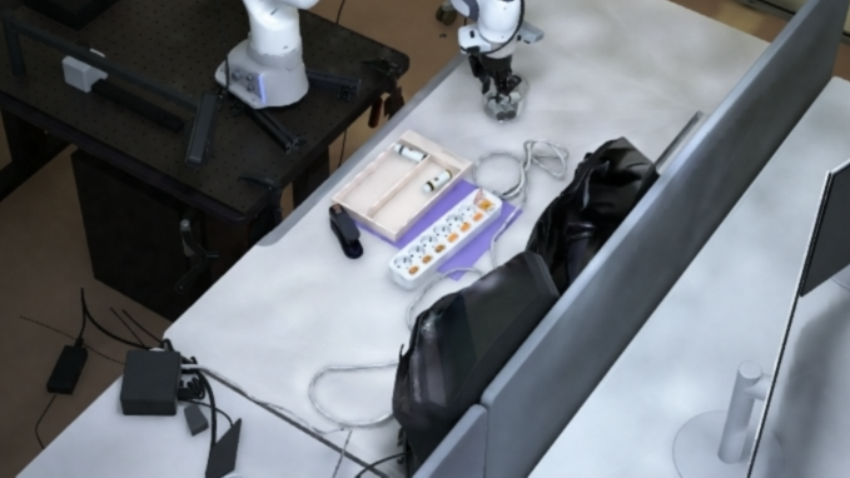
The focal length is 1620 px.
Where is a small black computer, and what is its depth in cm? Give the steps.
Pixel: (150, 379)
Endpoints: (157, 350), (157, 415)
Apparent span = 415 - 350 = 65 px
True span: about 13.5 cm
Depth = focal length * true span / apparent span = 1620 * 13.5 / 65 = 336.5 cm
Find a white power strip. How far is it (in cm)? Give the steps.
Pixel: (417, 260)
Endpoints: (434, 222), (458, 250)
Apparent span = sqrt((458 - 434)^2 + (250 - 222)^2) = 37 px
True span: about 8.2 cm
Depth = focal length * true span / apparent span = 1620 * 8.2 / 37 = 359.0 cm
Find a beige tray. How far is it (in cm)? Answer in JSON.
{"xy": [379, 199], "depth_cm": 359.7}
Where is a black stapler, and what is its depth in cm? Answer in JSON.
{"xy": [353, 250], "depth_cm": 350.7}
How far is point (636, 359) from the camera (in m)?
3.339
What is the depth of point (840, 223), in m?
3.203
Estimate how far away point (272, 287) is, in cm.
344.6
